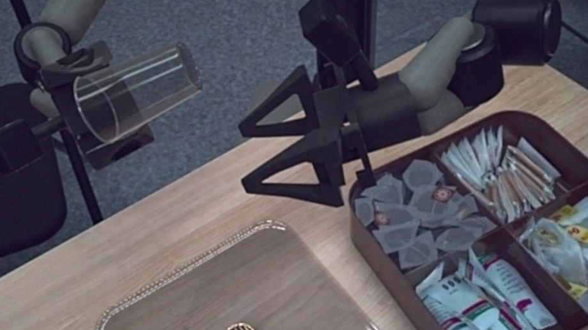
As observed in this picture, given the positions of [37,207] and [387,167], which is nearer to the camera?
[387,167]

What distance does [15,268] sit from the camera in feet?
4.984

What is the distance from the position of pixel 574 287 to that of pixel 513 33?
271 millimetres

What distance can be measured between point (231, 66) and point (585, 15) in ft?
3.294

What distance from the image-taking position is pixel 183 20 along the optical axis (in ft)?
6.832

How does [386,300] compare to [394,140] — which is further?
[386,300]

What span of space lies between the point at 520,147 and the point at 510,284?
190mm

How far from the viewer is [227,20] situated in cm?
206.7

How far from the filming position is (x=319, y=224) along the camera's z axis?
796 mm

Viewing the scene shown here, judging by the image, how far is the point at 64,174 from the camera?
1.699m

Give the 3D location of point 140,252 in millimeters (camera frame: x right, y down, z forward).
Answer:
(-179, 102, 785)

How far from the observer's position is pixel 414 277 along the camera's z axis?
69.3 cm

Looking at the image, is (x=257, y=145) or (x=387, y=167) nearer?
(x=387, y=167)

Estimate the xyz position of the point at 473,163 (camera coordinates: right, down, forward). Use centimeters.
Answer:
(20.0, -0.1, 77.6)

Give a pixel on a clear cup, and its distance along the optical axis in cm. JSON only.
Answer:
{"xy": [167, 76], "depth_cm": 56.0}

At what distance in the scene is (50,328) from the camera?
0.726 metres

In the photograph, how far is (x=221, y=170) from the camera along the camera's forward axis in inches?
33.88

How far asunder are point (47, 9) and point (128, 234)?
0.922ft

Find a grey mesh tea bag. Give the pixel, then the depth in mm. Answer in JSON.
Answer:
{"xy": [405, 234], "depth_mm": 713}
